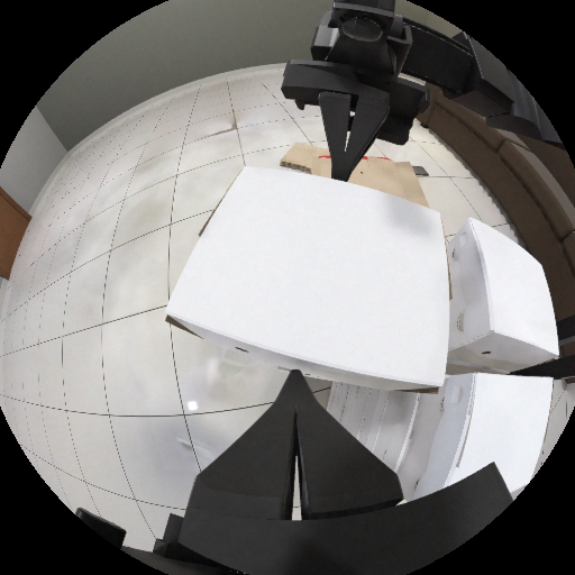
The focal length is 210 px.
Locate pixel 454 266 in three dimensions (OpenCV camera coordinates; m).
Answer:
(0.158, -0.020, 0.160)

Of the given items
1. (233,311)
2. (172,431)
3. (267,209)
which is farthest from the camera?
(172,431)

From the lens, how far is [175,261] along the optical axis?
78.9 cm

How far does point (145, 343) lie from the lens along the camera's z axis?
0.666m

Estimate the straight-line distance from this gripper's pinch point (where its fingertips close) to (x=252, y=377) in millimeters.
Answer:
575

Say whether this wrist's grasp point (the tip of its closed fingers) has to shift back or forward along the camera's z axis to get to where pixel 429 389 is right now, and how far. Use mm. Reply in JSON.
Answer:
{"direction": "back", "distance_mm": 18}

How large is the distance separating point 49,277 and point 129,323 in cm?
107.2

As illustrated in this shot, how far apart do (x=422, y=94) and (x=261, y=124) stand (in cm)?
153.0

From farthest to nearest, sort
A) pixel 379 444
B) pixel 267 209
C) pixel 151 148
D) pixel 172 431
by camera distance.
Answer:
pixel 151 148 > pixel 172 431 > pixel 379 444 > pixel 267 209

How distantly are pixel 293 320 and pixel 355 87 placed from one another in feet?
0.479

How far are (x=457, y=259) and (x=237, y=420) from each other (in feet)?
2.223

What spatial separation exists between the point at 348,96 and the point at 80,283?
1.378 metres

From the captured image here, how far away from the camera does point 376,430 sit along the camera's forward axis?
205 mm

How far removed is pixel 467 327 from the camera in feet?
0.398

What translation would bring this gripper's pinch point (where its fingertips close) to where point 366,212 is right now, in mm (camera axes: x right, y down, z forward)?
(41, -89, 9)

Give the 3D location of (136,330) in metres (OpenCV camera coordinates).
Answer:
(-0.593, 0.170, 0.685)

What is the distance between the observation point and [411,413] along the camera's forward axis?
0.150 metres

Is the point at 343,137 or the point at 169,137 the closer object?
the point at 343,137

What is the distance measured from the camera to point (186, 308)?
93mm

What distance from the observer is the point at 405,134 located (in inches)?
4.90

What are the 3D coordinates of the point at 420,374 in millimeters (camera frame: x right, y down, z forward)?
(59, 39, 77)

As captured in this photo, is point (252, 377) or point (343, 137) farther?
point (252, 377)

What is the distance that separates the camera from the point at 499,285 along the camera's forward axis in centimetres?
10.6

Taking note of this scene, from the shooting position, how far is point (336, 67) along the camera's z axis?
0.083 metres

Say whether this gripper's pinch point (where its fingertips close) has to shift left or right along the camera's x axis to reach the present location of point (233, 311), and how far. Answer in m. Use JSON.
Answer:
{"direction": "left", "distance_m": 0.028}

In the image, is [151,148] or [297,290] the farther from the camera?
[151,148]

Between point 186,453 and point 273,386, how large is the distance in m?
0.403
